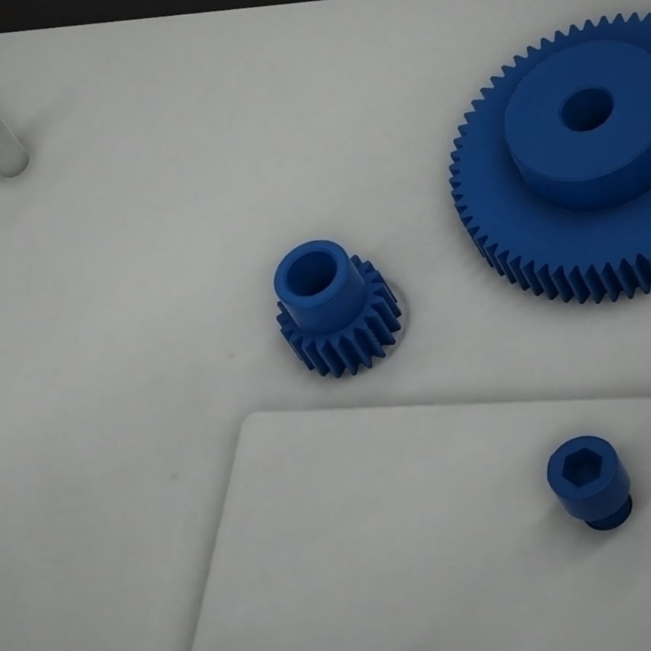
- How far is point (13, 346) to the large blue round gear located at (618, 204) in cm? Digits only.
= 13.4
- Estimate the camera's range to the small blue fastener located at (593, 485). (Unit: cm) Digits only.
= 47.3
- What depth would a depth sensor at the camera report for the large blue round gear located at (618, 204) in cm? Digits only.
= 52.7
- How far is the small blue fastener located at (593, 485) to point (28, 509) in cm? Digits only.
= 13.2
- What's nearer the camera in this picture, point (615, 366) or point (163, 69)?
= point (615, 366)
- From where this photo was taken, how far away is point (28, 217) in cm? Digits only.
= 59.7
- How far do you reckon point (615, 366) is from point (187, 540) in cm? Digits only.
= 8.9
